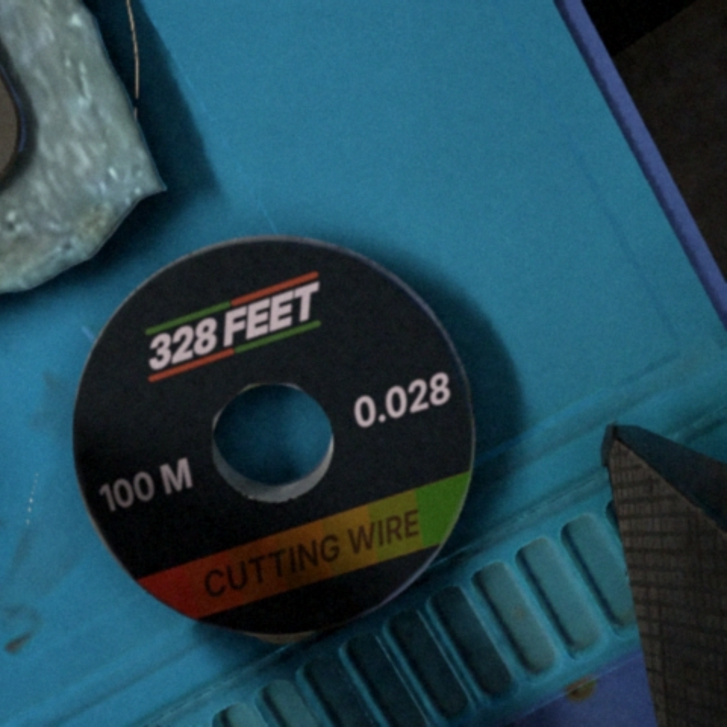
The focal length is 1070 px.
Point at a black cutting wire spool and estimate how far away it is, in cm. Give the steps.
Location: (397, 400)
Endpoints: (82, 372), (464, 499)
Span in the image = √((464 - 82)² + (499 - 372)²) = 403 px
Physical span ≈ 4.9 cm
Distance from the camera = focal length · physical span / span in the image = 1070 · 4.9 / 403 = 13.0 cm
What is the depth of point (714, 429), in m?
0.14
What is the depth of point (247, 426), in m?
0.14
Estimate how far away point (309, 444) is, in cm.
14.3
